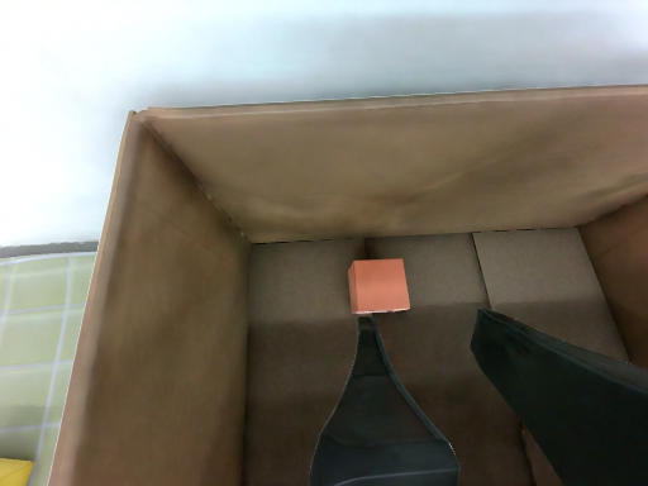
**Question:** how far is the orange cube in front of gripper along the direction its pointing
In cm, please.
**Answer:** around 6.5cm

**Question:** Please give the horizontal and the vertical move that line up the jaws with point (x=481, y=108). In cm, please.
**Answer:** right 1.8cm; up 9.1cm

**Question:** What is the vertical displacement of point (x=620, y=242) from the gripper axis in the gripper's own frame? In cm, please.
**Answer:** up 1.3cm

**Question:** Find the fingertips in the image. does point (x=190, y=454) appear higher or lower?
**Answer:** lower

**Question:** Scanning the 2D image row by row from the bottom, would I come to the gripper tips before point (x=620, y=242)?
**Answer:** yes

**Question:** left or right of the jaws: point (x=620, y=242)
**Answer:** right

